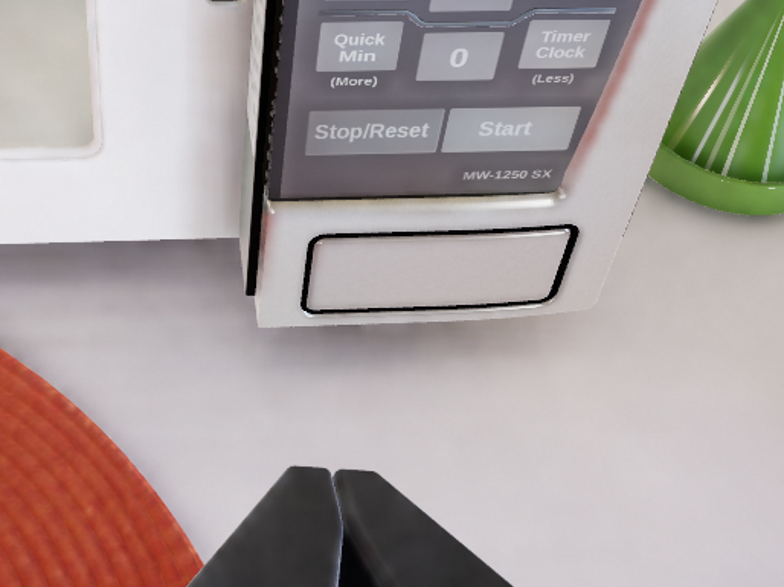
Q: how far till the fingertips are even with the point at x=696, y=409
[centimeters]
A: 17.7 centimeters
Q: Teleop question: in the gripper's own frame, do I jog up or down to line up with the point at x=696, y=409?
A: down
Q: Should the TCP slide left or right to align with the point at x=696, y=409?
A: right
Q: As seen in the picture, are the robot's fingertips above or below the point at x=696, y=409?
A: below
